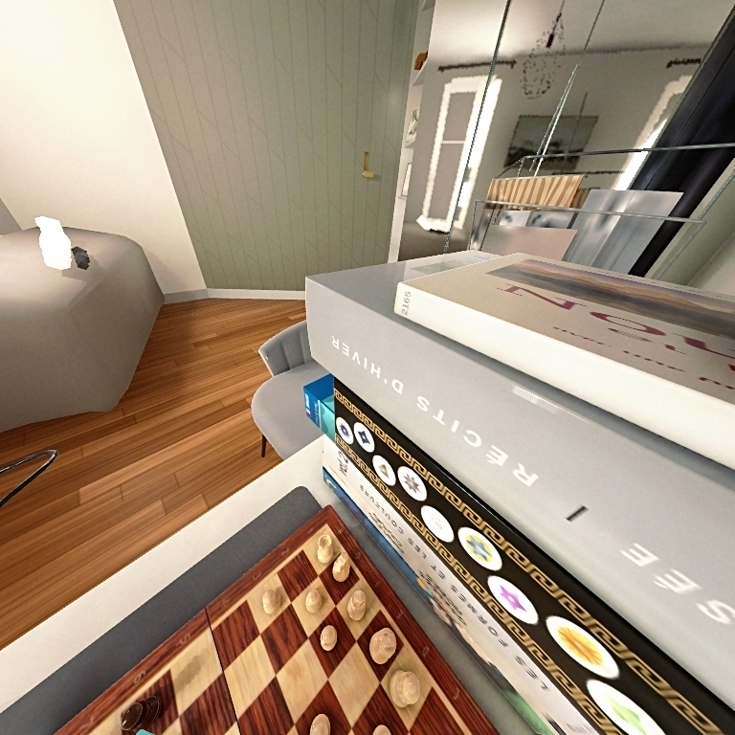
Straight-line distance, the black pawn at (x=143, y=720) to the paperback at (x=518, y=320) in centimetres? The direct distance between the black pawn at (x=143, y=720) and the paperback at (x=518, y=320) works out to 34.2 centimeters.
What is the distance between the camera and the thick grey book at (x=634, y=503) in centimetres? The scene depth at the thick grey book at (x=634, y=503) is 4.5 centimeters.
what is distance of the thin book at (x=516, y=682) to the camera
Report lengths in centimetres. The depth of the thin book at (x=516, y=682) is 19.0 centimeters.
